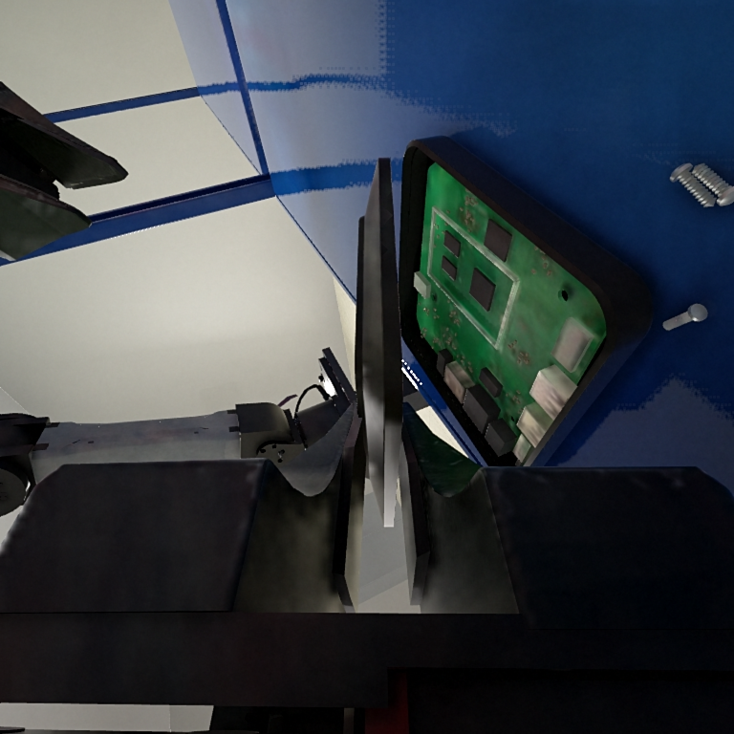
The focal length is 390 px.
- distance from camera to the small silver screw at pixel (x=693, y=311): 88mm.
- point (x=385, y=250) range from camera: 109mm.
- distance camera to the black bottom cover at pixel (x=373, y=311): 103mm.
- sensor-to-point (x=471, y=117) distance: 137mm.
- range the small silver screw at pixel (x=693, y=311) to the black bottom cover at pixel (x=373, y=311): 73mm.
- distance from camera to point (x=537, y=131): 114mm.
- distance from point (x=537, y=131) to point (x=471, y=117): 33mm.
